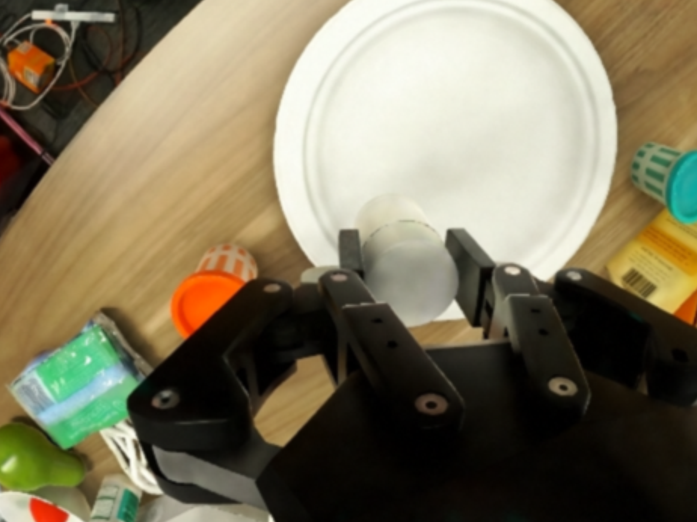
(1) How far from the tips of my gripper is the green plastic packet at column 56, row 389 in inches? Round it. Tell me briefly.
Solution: About 11 inches straight-line.
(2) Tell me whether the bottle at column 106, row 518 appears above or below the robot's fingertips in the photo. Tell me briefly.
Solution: The bottle at column 106, row 518 appears below the robot's fingertips in the photo.
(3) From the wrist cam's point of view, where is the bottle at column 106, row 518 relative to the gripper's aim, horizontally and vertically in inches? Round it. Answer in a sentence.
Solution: The offset is 9 inches left and 11 inches down.
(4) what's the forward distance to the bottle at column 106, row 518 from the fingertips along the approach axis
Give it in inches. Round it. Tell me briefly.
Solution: Around 2 inches to go.
